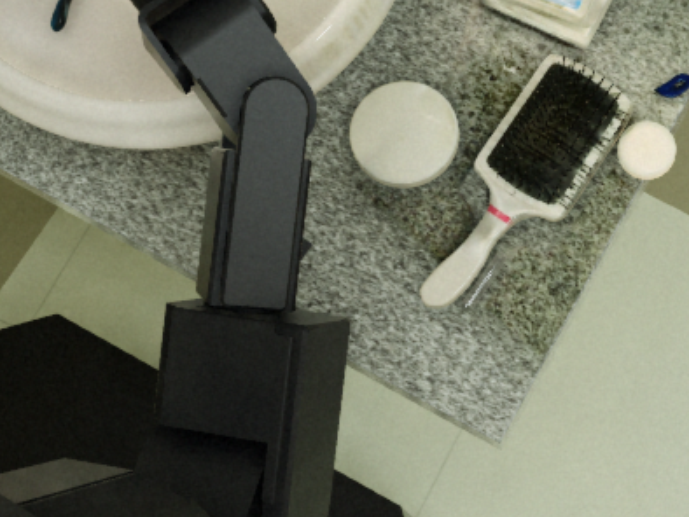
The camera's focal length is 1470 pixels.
1. Not the length, the width: how wide is the white round container @ (651, 152)?
about 47 millimeters
2. Not the length, the width: how wide is the white round lid @ (403, 137)?
about 86 millimeters
